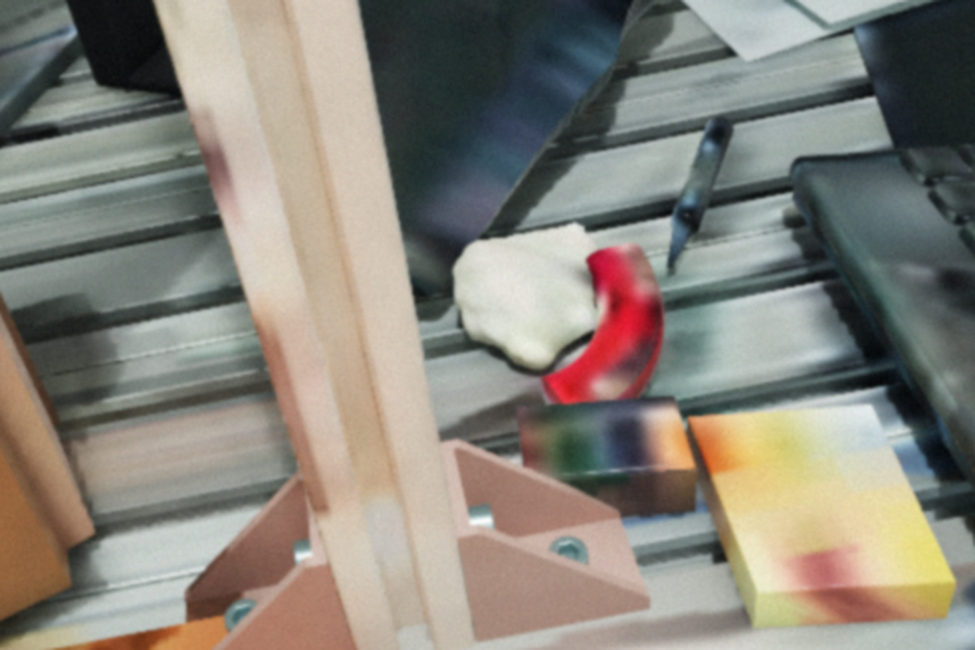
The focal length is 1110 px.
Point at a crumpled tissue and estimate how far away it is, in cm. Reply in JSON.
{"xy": [516, 310], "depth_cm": 34.3}
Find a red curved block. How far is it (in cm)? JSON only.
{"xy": [627, 341], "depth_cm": 32.9}
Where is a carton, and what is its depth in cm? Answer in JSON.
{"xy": [42, 464], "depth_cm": 29.5}
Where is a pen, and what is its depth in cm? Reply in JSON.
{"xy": [696, 185], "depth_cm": 38.6}
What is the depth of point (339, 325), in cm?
21.9
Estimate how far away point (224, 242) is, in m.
0.422
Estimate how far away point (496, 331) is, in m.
0.343
